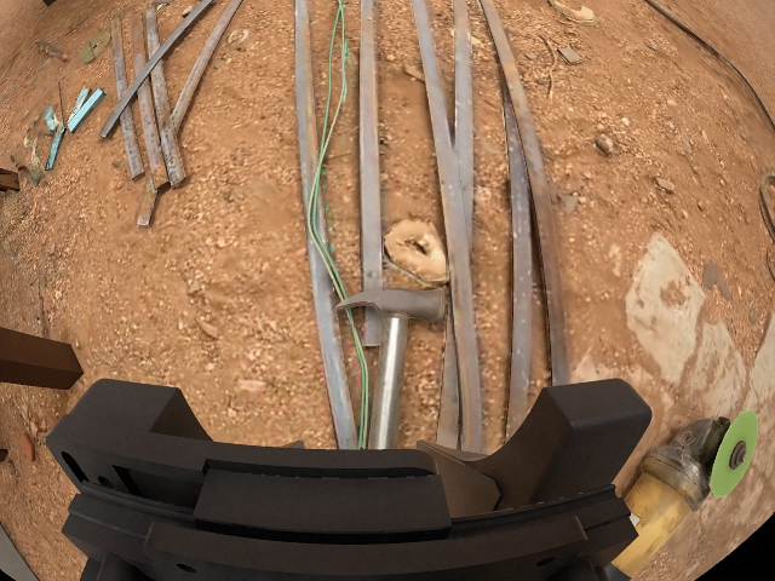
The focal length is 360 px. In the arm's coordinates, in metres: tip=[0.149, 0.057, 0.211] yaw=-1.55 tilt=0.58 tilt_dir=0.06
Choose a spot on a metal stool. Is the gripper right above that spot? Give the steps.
Metal stool: pixel (58, 364)
Where the gripper would land: (362, 401)
Error right in the picture ≈ -0.317 m
Error up in the picture ≈ 0.012 m
Picture right, in the arm's axes = (cos(yaw), sin(yaw)) = (cos(-1.55), sin(-1.55)) = (0.021, -1.000)
Picture up, in the arm's axes = (-sin(yaw), cos(yaw)) = (1.000, 0.021)
Move = error right * picture right + error up * picture up = -0.317 * (0.021, -1.000) + 0.012 * (1.000, 0.021) = (0.005, 0.317) m
New position = tip + move = (0.149, 0.057) + (0.005, 0.317) = (0.154, 0.374) m
Length of the move = sqrt(0.005^2 + 0.317^2) = 0.317 m
Lined up (within 0.02 m)? 0.317 >= 0.02, so no
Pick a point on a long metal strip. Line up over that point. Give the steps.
Long metal strip: pixel (373, 226)
Where the gripper would land: (362, 401)
Error right in the picture ≈ 0.008 m
Error up in the picture ≈ 0.150 m
Picture right, in the arm's axes = (cos(yaw), sin(yaw)) = (cos(-1.55), sin(-1.55)) = (0.021, -1.000)
Picture up, in the arm's axes = (-sin(yaw), cos(yaw)) = (1.000, 0.021)
Move = error right * picture right + error up * picture up = 0.008 * (0.021, -1.000) + 0.150 * (1.000, 0.021) = (0.150, -0.005) m
New position = tip + move = (0.149, 0.057) + (0.150, -0.005) = (0.299, 0.052) m
Length of the move = sqrt(0.150^2 + (-0.005)^2) = 0.150 m
Lined up before the move (within 0.02 m)? 0.150 >= 0.02, so no
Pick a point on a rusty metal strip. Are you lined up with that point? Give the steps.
Rusty metal strip: pixel (162, 96)
Where the gripper would land: (362, 401)
Error right in the picture ≈ -0.242 m
Error up in the picture ≈ 0.321 m
Picture right, in the arm's axes = (cos(yaw), sin(yaw)) = (cos(-1.55), sin(-1.55)) = (0.021, -1.000)
Picture up, in the arm's axes = (-sin(yaw), cos(yaw)) = (1.000, 0.021)
Move = error right * picture right + error up * picture up = -0.242 * (0.021, -1.000) + 0.321 * (1.000, 0.021) = (0.316, 0.249) m
New position = tip + move = (0.149, 0.057) + (0.316, 0.249) = (0.465, 0.306) m
Length of the move = sqrt(0.316^2 + 0.249^2) = 0.402 m
Lined up (within 0.02 m)? 0.402 >= 0.02, so no
